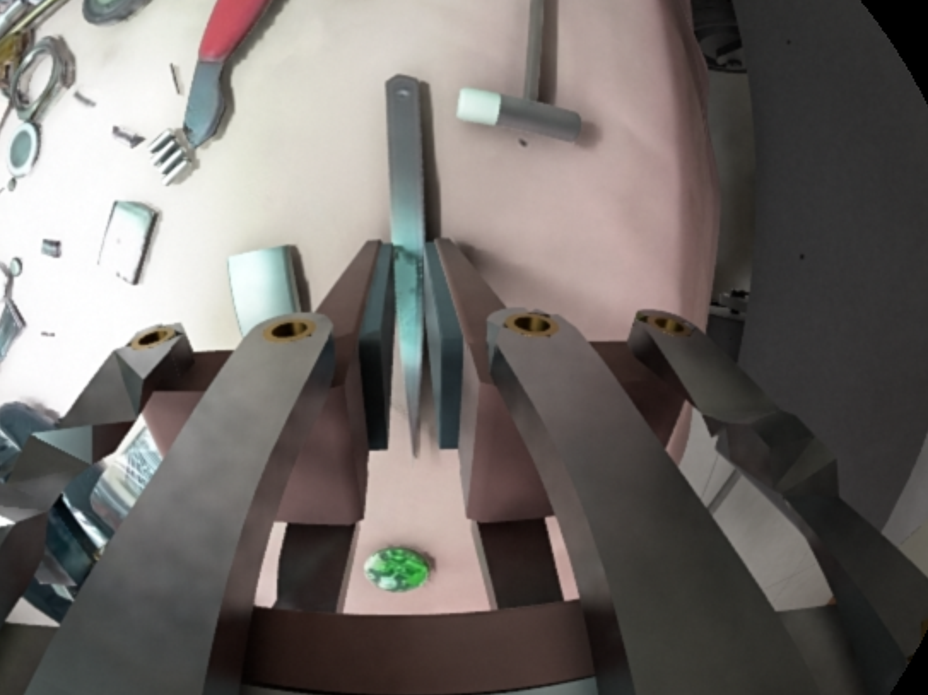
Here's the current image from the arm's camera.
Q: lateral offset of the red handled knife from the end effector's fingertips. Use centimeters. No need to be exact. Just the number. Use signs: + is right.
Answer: -5
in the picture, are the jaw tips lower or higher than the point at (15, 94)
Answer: lower
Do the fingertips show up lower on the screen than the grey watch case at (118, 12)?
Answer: yes
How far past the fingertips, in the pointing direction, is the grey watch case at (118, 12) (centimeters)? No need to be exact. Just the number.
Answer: 2
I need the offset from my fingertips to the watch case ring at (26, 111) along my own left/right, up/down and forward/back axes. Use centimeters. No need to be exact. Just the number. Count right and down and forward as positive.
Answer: -14, -8, 1
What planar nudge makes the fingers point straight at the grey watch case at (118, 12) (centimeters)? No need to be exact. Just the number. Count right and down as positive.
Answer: -10, -10
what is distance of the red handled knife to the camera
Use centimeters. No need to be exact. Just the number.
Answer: 8
